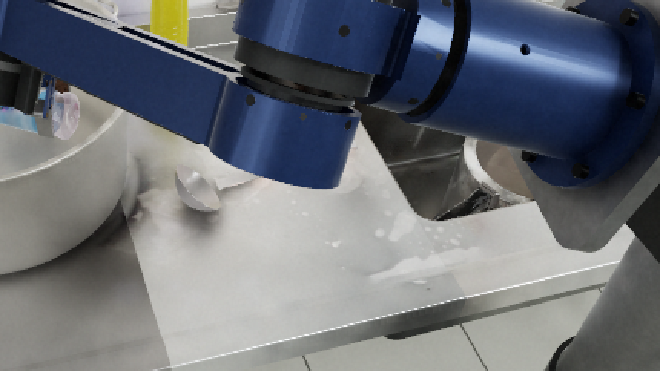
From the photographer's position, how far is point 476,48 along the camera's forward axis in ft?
1.65

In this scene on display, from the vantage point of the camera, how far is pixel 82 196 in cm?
105.5

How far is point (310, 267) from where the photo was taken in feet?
3.77

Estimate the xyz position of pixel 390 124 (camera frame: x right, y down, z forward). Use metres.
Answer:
(0.115, -0.116, 1.669)

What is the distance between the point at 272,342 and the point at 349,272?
161 millimetres

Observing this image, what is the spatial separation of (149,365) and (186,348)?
49mm

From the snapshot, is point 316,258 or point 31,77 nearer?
point 31,77

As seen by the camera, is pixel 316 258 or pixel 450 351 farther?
pixel 450 351

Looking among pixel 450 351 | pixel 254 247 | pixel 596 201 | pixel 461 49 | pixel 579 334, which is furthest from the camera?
pixel 450 351

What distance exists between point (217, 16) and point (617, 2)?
3.082 ft

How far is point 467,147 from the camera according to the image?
152.2 cm

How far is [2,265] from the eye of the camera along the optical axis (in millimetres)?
1047

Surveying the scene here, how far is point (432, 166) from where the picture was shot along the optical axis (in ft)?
5.79

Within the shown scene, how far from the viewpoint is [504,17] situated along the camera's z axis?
0.52 meters

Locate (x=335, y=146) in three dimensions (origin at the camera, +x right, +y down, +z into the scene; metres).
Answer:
(0.003, -0.023, 0.503)

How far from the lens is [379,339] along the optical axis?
2.18 meters

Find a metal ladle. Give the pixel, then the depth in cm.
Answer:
[198,192], 121.4 cm

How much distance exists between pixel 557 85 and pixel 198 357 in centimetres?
62.8
